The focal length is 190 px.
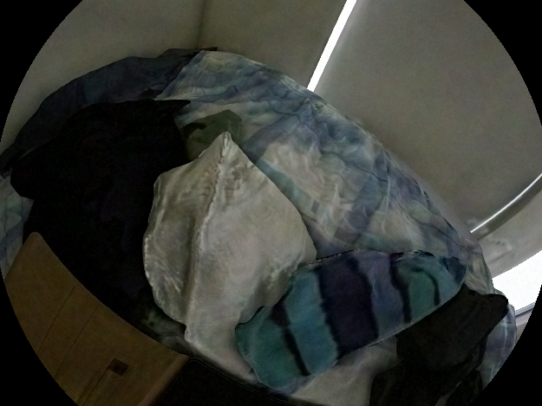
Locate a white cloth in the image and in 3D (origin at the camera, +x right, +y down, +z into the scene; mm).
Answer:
(220, 281), at (-54, 84, 189)

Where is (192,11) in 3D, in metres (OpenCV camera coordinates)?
(-0.432, -1.054, 0.621)

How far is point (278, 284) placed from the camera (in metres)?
0.224

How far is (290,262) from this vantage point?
243 mm

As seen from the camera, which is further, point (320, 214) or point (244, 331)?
point (320, 214)

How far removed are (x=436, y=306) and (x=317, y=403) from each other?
0.767ft

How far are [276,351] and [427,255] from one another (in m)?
0.282

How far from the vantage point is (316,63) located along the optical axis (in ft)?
2.180

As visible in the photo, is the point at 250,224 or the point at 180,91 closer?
the point at 250,224

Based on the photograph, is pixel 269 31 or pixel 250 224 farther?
pixel 269 31

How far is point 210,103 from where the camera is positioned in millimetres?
404

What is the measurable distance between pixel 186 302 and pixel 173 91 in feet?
1.851

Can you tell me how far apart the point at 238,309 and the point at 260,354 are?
0.071 m

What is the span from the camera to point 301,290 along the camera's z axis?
0.218 m

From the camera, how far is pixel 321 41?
1.913ft

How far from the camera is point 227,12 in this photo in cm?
63.6

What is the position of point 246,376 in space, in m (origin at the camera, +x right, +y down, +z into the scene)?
(-0.032, 0.225, 0.178)

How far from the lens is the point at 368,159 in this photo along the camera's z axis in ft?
1.234
